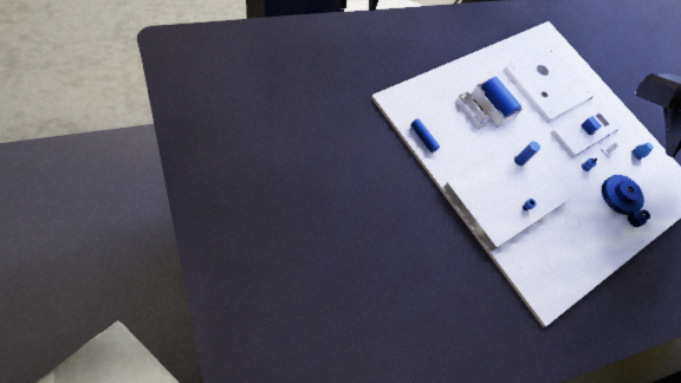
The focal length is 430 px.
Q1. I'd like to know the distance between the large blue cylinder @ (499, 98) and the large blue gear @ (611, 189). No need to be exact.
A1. 8 inches

